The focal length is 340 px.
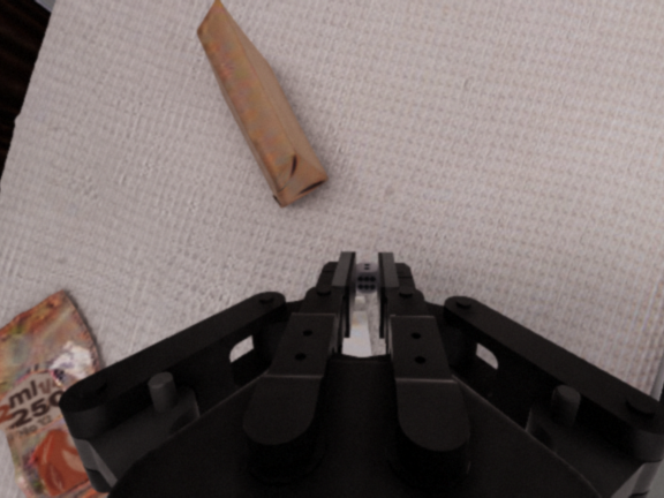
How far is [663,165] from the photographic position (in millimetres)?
266

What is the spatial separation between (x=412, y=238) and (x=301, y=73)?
182mm

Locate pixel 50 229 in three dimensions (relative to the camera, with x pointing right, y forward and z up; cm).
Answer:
(-26.6, 35.0, 1.8)

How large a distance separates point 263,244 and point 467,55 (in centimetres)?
24.8

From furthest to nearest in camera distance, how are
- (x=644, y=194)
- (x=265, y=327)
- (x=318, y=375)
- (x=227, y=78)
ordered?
(x=644, y=194) → (x=227, y=78) → (x=265, y=327) → (x=318, y=375)

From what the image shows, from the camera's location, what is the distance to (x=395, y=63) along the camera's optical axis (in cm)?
30.3

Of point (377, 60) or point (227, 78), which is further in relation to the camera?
point (377, 60)

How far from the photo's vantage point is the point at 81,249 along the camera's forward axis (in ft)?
1.13

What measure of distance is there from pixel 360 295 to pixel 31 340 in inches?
11.89

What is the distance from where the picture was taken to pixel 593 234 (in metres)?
0.27

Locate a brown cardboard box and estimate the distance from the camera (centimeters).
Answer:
[254,106], 22.5 centimeters

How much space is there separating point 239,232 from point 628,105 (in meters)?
0.36

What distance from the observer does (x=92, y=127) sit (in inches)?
13.63

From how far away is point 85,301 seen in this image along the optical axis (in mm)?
342

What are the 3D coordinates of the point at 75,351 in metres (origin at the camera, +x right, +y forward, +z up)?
(-0.231, 0.333, -0.093)

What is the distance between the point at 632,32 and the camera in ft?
0.89

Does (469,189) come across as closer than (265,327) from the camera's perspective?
No

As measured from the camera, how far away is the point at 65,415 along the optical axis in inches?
2.92
